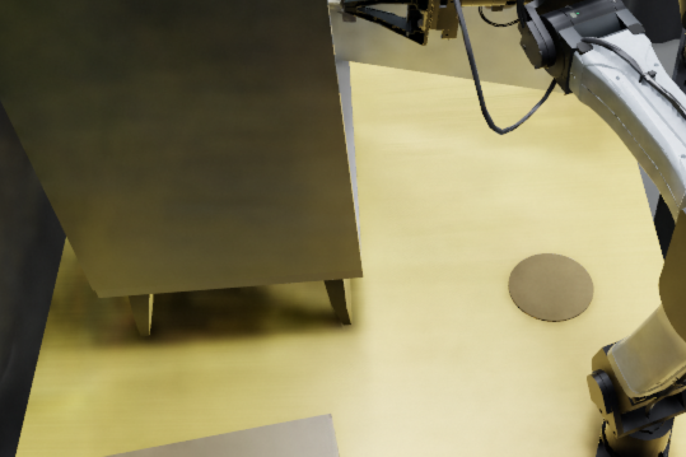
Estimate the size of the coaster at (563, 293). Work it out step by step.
Physical span ~ 10.4 cm
Edge pixels: (508, 287), (594, 287)
Span in the image = 594 - 508 = 86 px
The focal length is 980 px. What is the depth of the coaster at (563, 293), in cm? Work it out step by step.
Depth = focal length * physical span / span in the image = 980 * 10.4 / 86 = 118.5 cm
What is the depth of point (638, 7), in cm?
247.3
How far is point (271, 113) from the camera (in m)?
0.94
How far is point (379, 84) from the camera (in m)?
1.51
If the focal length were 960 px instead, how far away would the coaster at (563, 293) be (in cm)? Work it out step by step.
Depth = focal length * physical span / span in the image = 960 * 10.4 / 86 = 116.1 cm
